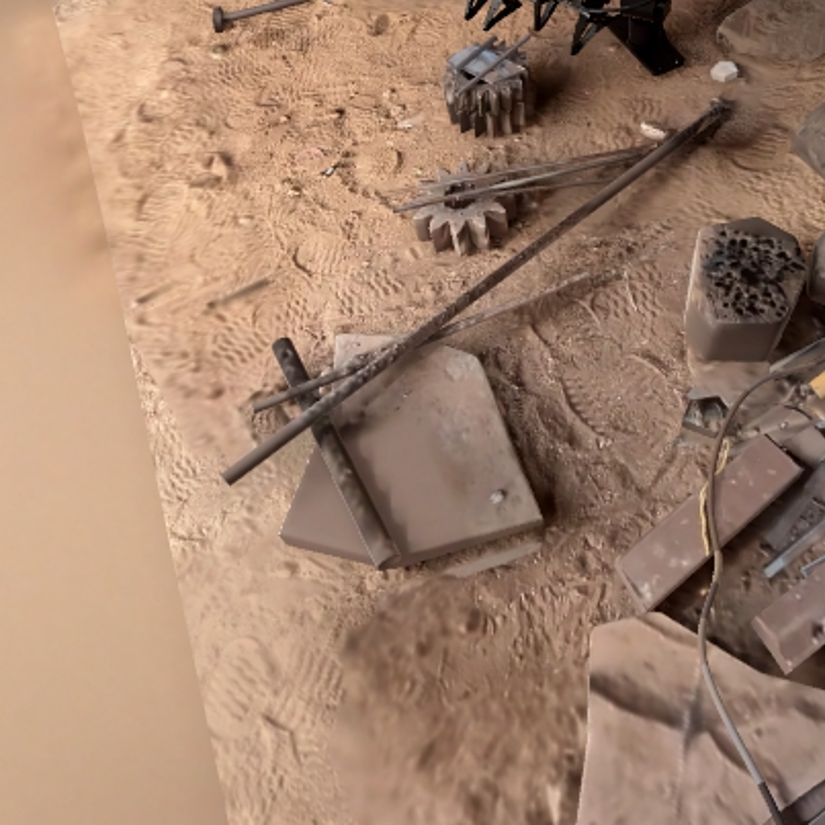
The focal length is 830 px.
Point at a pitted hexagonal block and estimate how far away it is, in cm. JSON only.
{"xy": [735, 312], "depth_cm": 116.2}
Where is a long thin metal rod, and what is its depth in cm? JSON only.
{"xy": [674, 142], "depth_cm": 150.1}
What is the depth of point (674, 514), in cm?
108.1
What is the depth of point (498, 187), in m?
1.477
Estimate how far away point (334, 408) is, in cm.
130.0
